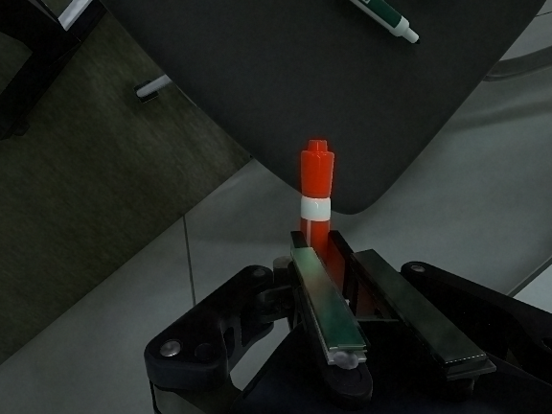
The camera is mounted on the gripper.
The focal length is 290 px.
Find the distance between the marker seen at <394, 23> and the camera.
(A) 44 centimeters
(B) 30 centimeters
B
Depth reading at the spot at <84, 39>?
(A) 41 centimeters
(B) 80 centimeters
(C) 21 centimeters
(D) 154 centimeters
B
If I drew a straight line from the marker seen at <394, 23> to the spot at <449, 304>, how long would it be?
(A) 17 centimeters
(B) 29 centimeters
B
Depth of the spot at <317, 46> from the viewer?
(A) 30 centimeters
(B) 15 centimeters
A
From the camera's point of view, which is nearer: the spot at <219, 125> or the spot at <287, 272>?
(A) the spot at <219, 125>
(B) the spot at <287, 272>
B
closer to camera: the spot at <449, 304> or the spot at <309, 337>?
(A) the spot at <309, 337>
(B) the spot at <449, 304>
A
